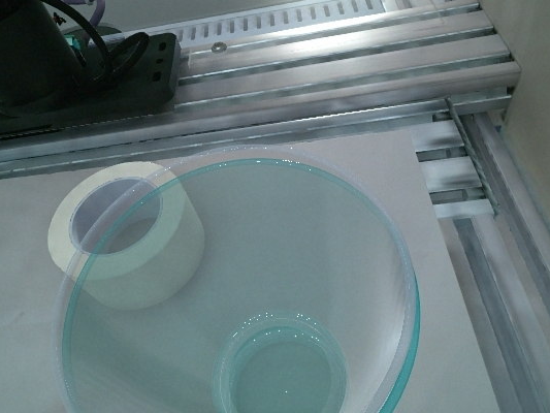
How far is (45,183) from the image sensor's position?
0.26 meters

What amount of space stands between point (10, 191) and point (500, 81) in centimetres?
31.7

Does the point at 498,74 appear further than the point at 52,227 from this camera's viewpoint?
Yes

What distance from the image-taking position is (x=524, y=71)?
252 mm

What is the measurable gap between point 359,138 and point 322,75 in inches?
2.45

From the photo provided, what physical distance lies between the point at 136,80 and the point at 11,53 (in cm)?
7.3

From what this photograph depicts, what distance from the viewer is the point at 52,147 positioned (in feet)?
0.94

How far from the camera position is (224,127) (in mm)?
280

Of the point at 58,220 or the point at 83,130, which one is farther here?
the point at 83,130

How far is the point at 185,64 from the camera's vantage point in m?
0.31

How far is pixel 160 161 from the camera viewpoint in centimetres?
25.9

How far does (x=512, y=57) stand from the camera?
0.26 metres

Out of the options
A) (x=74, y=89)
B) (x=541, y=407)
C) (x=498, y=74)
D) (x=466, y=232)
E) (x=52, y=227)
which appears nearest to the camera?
(x=541, y=407)

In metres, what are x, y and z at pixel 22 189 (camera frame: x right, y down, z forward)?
(-0.163, -0.011, 0.263)

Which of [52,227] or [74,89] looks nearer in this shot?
[52,227]

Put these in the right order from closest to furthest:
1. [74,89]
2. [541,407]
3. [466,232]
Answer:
[541,407], [466,232], [74,89]

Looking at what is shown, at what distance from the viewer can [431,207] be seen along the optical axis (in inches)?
8.33

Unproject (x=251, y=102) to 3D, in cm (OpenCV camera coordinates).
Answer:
(-1.6, -6.9, 27.6)

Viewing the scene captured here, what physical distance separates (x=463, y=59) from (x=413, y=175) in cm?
10.0

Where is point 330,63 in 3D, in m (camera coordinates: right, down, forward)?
(0.038, -0.099, 0.288)

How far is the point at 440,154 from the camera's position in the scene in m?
0.25

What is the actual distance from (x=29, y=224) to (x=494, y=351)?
0.25m

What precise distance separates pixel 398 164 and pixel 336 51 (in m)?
0.11
